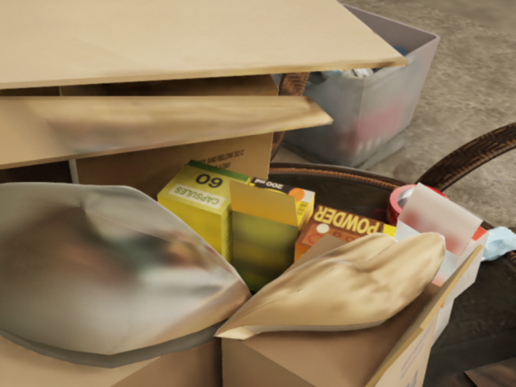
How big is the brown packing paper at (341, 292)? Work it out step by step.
Physical size ≈ 22.6 cm
Edge pixels: (238, 339), (445, 247)
Apparent size = √((445 − 238)² + (339 − 247)²) = 227 px
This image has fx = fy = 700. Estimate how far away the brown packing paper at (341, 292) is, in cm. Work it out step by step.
Depth = focal length × physical size ÷ apparent size = 700 × 22.6 ÷ 227 = 69.7 cm
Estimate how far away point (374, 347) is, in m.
0.66
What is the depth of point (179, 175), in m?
1.01
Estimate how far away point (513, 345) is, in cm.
95.6
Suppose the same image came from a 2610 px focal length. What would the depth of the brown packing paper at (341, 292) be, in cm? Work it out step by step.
Depth = focal length × physical size ÷ apparent size = 2610 × 22.6 ÷ 227 = 259.9 cm
